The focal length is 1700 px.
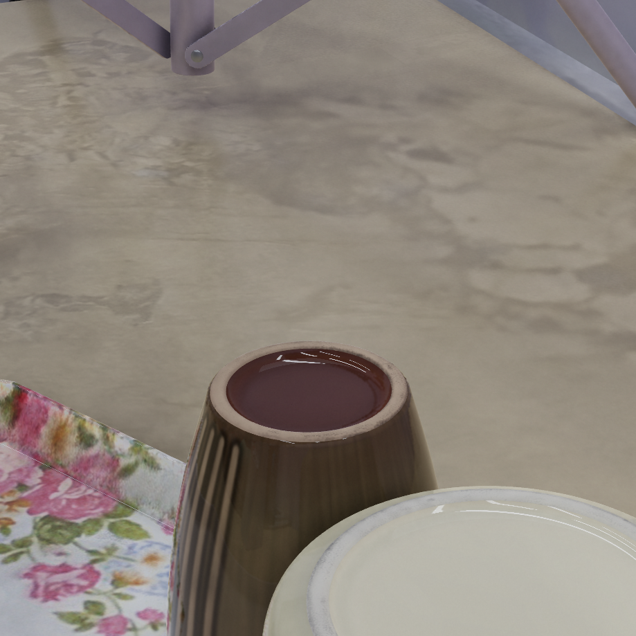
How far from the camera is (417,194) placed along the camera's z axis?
66.6 cm

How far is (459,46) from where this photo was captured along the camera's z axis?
82.2cm

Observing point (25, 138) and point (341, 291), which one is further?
point (25, 138)

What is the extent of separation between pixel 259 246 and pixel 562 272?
111mm

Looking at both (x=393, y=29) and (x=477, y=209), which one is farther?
(x=393, y=29)

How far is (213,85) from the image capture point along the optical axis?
77.6cm

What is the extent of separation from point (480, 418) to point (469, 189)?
173 mm

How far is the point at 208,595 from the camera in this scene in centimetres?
35.2

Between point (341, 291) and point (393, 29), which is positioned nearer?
point (341, 291)

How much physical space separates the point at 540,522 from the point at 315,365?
0.239ft

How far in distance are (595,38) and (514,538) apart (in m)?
0.435

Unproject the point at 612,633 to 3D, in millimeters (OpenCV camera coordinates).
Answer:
(49, 53, 285)

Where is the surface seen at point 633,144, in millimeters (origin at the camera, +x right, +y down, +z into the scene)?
(132, -72, 710)

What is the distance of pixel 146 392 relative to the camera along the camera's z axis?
1.747ft

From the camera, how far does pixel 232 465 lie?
34.2 centimetres

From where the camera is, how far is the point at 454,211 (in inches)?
25.67

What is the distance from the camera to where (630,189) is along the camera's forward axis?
0.669 meters
